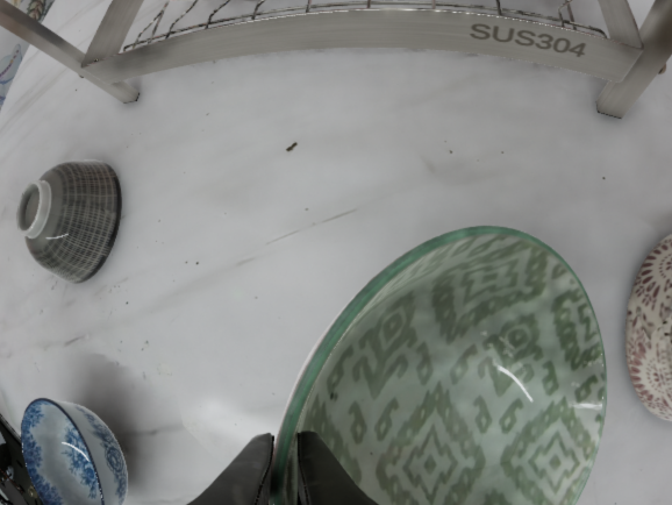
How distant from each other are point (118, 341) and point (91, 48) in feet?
0.782

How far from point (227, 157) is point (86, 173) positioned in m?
0.122

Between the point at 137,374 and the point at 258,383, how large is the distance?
4.08 inches

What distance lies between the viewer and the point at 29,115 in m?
0.337

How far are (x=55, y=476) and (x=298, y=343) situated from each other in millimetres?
253

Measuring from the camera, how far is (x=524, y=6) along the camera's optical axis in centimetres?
19.8

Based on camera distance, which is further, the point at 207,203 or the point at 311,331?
the point at 207,203

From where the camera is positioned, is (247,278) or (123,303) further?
(123,303)

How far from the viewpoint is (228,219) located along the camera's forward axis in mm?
226

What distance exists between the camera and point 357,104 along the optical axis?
0.710ft

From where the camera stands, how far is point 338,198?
8.27 inches

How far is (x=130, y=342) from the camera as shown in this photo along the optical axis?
0.234 metres

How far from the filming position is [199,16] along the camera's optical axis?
0.270 metres

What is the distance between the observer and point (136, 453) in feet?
0.721

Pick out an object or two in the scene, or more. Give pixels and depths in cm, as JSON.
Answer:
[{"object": "dark grey bowl", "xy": [72, 226], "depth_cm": 21.8}, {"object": "silver metal dish rack", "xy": [626, 52], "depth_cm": 11.6}]

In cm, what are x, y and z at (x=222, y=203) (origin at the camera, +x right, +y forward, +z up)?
(-7.5, 22.9, 3.3)

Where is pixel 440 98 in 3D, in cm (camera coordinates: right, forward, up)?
(6.6, 20.4, 9.5)

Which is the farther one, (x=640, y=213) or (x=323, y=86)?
(x=323, y=86)
